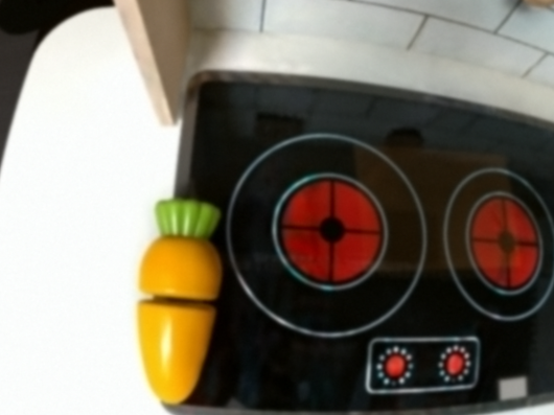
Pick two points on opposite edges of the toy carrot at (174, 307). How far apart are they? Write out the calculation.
True size ≈ 8.8 cm
Endpoints: (159, 400), (192, 199)
Size in pixels = √((192 - 159)² + (400 - 199)²) = 204 px
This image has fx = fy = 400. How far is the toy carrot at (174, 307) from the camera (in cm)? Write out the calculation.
Distance = focal length · true size / size in pixels = 400 · 8.8 / 204 = 17.3 cm
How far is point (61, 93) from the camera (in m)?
0.223
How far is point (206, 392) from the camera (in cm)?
18.7
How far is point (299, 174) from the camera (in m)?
0.209
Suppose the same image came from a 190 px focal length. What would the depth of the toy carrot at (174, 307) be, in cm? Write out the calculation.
Distance = focal length · true size / size in pixels = 190 · 8.8 / 204 = 8.2 cm
